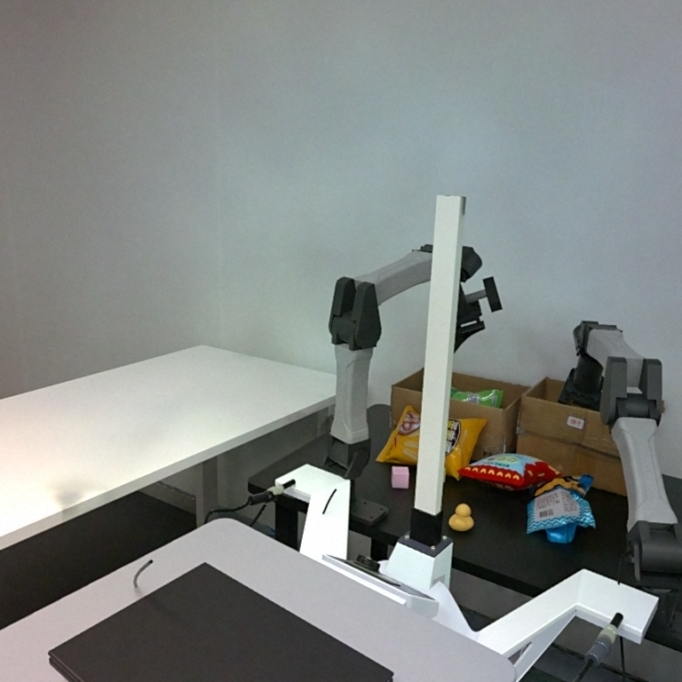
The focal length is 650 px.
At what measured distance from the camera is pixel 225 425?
160.6cm

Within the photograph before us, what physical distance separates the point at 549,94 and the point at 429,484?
39.30 inches

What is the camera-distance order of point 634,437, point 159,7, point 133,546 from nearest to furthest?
point 634,437
point 159,7
point 133,546

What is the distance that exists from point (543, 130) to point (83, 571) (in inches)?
76.36

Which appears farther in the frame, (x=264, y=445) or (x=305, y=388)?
(x=264, y=445)

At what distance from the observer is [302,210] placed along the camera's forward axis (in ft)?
6.498

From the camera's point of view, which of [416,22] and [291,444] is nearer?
[416,22]

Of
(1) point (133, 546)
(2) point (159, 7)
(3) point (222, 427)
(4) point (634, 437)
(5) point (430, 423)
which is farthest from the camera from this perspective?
(1) point (133, 546)

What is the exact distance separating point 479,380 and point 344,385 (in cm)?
59.7

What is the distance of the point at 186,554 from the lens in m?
0.962

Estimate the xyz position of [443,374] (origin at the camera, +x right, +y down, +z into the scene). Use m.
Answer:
(0.158, 0.051, 1.008)

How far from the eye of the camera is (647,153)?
56.99 inches

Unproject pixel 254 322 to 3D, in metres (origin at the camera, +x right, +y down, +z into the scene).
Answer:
(-0.288, -0.061, 2.180)

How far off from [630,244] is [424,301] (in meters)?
0.546

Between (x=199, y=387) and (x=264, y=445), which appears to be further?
(x=264, y=445)

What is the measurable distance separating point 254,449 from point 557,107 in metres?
1.456

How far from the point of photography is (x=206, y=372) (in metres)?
1.994

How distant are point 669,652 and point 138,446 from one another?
1.408 meters

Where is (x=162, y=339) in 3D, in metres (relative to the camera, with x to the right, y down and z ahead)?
(-0.665, -0.005, 2.444)

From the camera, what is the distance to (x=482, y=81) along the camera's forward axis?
1.610 meters

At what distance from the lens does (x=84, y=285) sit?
2631 millimetres

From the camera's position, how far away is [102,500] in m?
1.273

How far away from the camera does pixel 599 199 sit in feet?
4.989
